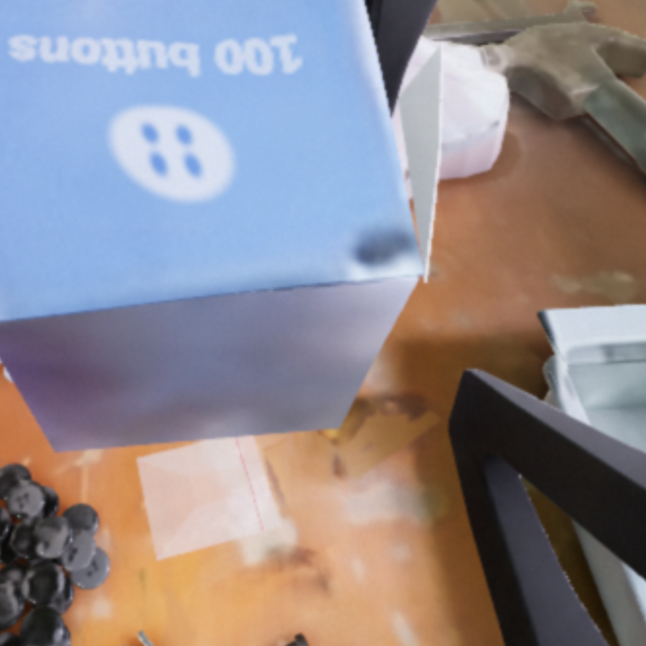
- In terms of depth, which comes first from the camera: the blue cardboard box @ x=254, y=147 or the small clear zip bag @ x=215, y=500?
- the blue cardboard box
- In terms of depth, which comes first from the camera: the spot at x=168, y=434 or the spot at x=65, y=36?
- the spot at x=65, y=36
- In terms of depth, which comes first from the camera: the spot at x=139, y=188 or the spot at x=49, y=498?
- the spot at x=139, y=188
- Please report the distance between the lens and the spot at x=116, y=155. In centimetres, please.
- 9.8 cm
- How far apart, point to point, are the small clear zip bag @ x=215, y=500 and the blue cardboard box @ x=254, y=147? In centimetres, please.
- 18.5 cm
